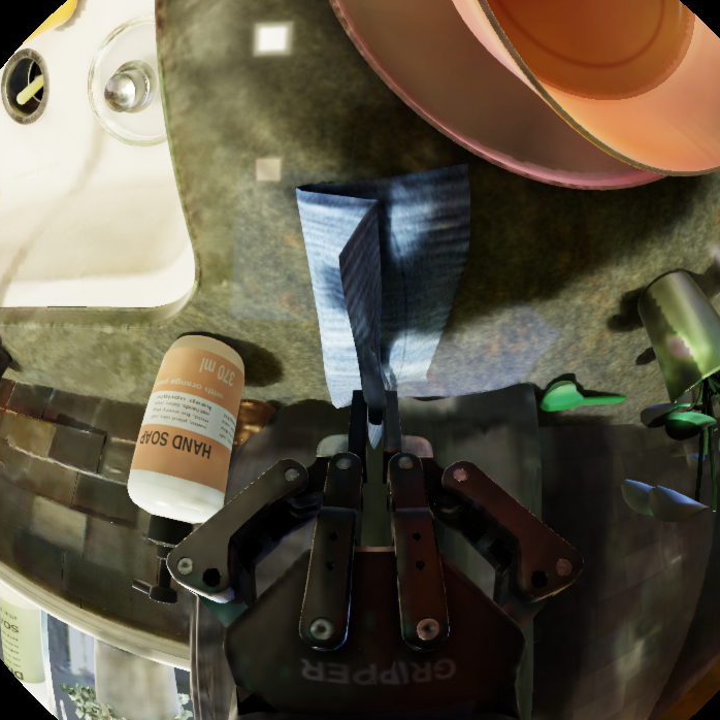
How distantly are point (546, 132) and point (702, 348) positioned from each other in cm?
14.9

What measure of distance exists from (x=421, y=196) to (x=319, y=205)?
0.147ft

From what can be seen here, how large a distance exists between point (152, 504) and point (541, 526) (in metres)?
0.19

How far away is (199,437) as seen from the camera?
0.591ft

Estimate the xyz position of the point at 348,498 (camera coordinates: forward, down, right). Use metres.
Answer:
(0.097, 0.044, -0.004)

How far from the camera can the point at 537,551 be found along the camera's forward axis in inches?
2.98

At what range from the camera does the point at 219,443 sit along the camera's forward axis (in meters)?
0.19

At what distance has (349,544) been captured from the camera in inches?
3.16

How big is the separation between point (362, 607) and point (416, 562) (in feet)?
0.06

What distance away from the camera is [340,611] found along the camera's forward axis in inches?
2.52

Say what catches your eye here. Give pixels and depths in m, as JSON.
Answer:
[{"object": "green utensil", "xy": [562, 392], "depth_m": 0.267}, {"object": "green leafy plant", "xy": [691, 333], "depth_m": 0.121}, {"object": "hand soap bottle", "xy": [189, 374], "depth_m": 0.196}, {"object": "blue cloth", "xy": [371, 264], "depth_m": 0.125}]

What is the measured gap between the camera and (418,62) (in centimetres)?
8.0

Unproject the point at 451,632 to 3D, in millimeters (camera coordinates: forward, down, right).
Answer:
(62, 71, 23)

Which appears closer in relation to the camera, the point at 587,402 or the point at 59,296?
the point at 59,296

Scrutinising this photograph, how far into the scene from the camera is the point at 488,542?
0.308ft

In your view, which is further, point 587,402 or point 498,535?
point 587,402

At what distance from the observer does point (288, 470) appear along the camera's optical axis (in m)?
0.11

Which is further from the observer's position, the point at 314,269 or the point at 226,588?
the point at 314,269
